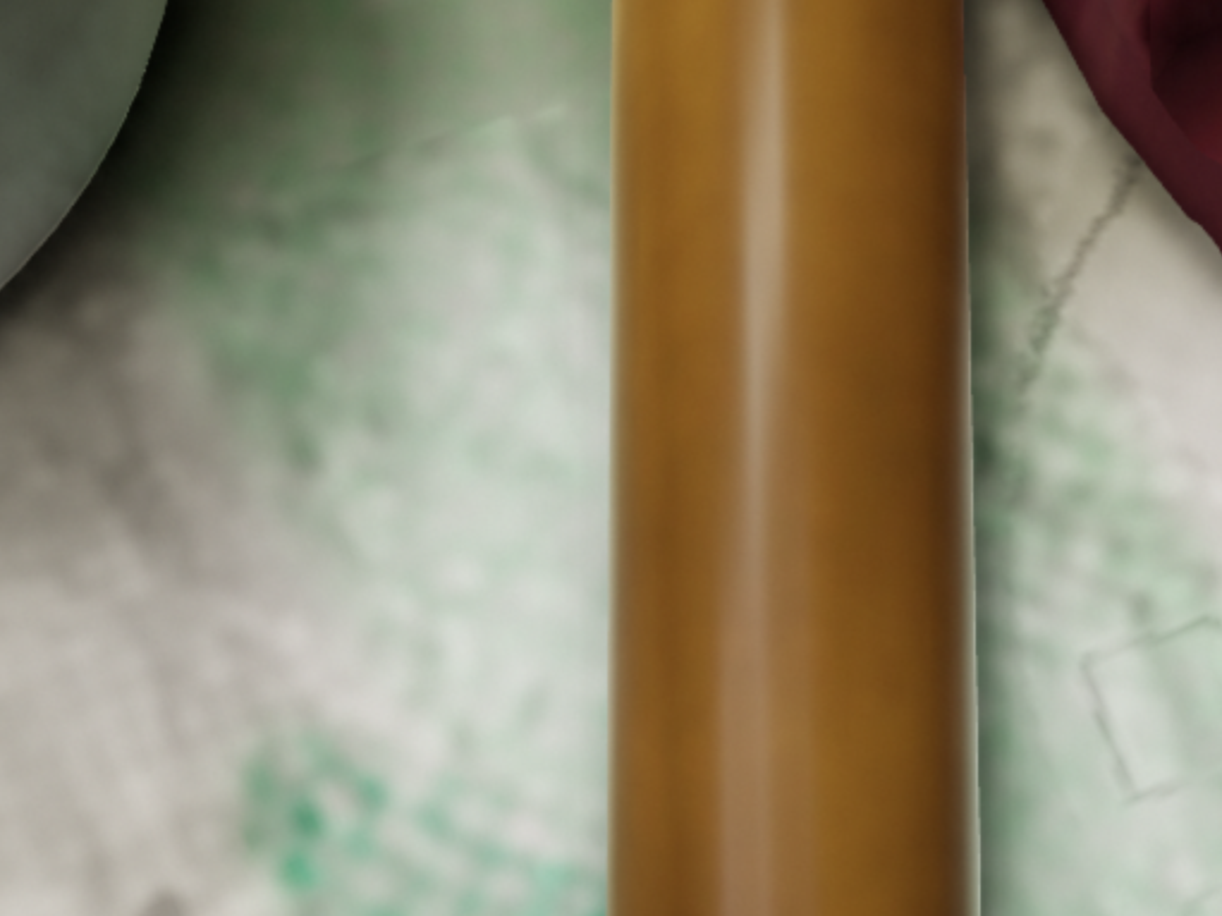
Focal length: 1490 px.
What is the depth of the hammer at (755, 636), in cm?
10.1
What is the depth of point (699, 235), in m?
0.099
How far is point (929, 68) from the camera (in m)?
0.104
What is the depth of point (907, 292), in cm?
9.9
